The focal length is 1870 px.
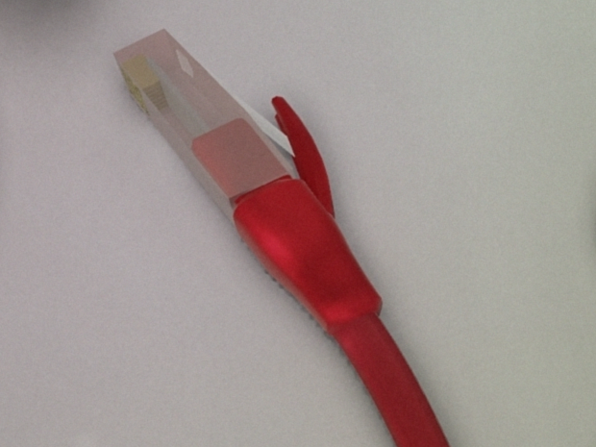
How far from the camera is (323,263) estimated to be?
222 millimetres

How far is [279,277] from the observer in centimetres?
22.6

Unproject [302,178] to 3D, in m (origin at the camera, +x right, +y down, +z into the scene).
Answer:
(0.001, -0.005, 0.227)

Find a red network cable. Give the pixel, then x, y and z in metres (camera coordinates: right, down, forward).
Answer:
[388, 384], at (0.011, 0.019, 0.222)

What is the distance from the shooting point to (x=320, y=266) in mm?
222

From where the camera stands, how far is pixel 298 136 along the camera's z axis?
0.744 feet

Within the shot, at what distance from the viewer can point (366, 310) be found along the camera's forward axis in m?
0.222

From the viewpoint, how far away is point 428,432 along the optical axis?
0.221 meters

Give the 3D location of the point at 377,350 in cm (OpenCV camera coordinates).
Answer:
(0.9, 1.5, 22.2)

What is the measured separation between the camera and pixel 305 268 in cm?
22.1

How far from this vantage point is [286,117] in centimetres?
22.8
